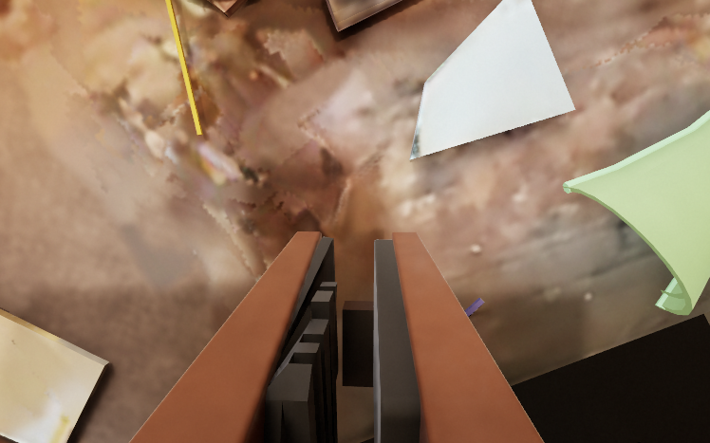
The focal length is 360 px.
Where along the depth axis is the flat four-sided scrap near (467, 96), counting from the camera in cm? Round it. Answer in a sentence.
It's 9 centimetres away.

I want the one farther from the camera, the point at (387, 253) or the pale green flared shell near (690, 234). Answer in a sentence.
My answer is the pale green flared shell near (690, 234).

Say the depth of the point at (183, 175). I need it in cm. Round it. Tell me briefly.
Around 10 centimetres.

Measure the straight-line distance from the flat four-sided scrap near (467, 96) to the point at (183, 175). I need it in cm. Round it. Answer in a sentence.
It's about 8 centimetres.

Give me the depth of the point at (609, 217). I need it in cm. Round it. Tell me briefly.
About 9 centimetres from the camera.

